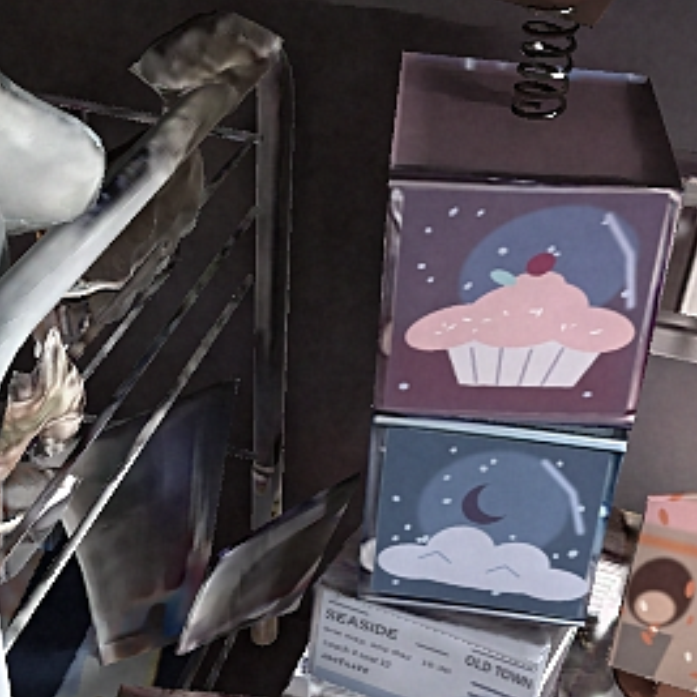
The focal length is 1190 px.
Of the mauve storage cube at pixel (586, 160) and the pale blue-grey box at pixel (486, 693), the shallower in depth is the mauve storage cube.
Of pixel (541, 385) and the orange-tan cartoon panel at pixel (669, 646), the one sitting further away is the orange-tan cartoon panel at pixel (669, 646).
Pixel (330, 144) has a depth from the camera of 0.52m.
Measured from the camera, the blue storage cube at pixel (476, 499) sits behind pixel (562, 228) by 0.06m.
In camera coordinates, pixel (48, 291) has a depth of 0.32m.
